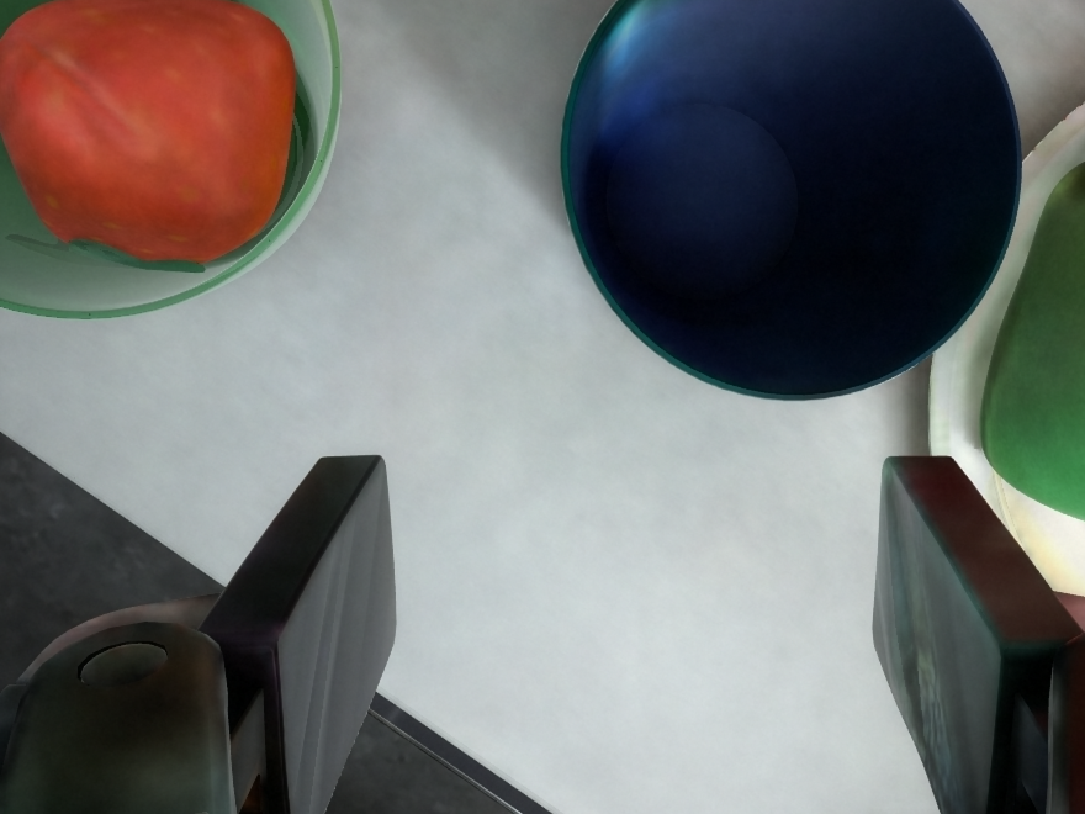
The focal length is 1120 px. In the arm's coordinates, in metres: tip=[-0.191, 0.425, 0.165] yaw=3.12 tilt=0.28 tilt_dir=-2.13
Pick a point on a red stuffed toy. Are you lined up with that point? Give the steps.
Red stuffed toy: at (133, 153)
Going straight down, the gripper lands at: (547, 408)
Offset right in the picture ≈ -0.073 m
Offset up in the picture ≈ 0.048 m
Picture right, in the arm's axes = (cos(yaw), sin(yaw)) = (cos(3.12), sin(3.12)) = (-1.000, 0.022)
Picture up, in the arm's axes = (-sin(yaw), cos(yaw)) = (-0.022, -1.000)
Move = offset right × picture right + offset up × picture up = -0.073 × (-1.000, 0.022) + 0.048 × (-0.022, -1.000) = (0.072, -0.050) m
Goal = tip + move = (-0.191, 0.425) + (0.072, -0.050) = (-0.119, 0.375) m
Length of the move = √(0.072² + (-0.050)²) = 0.088 m
Lined up (within 0.02 m)? 0.088 ≥ 0.02, so no
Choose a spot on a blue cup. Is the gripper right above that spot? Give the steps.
Blue cup: at (702, 136)
Going straight down, the gripper lands at: (547, 408)
Offset right in the picture ≈ 0.034 m
Offset up in the picture ≈ 0.062 m
Picture right, in the arm's axes = (cos(yaw), sin(yaw)) = (cos(3.12), sin(3.12)) = (-1.000, 0.022)
Picture up, in the arm's axes = (-sin(yaw), cos(yaw)) = (-0.022, -1.000)
Move = offset right × picture right + offset up × picture up = 0.034 × (-1.000, 0.022) + 0.062 × (-0.022, -1.000) = (-0.035, -0.061) m
Goal = tip + move = (-0.191, 0.425) + (-0.035, -0.061) = (-0.226, 0.364) m
Length of the move = √((-0.035)² + (-0.061)²) = 0.070 m
Lined up (within 0.02 m)? 0.070 ≥ 0.02, so no
